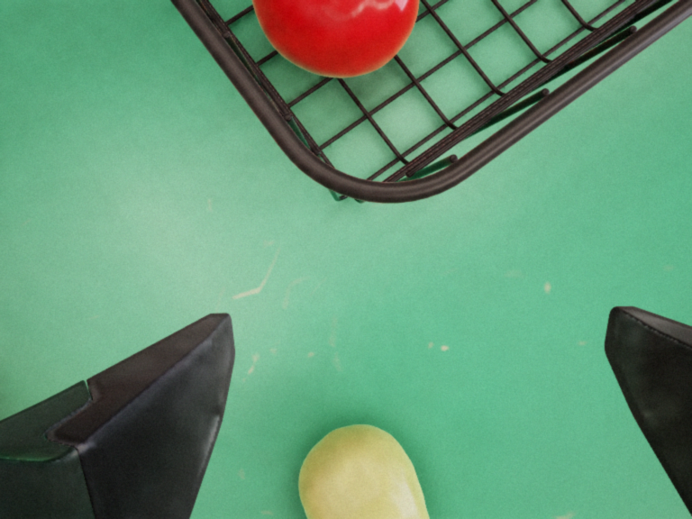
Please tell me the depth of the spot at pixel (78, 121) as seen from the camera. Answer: ~25.2 cm
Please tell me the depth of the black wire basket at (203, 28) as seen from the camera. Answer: ~12.8 cm
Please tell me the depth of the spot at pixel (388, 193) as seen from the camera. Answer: ~12.4 cm
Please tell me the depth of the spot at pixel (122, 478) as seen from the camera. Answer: ~6.7 cm
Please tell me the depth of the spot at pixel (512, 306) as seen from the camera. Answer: ~24.6 cm
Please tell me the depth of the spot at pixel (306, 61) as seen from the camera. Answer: ~21.9 cm
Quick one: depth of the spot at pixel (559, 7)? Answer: ~26.8 cm
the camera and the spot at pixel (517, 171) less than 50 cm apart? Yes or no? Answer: yes
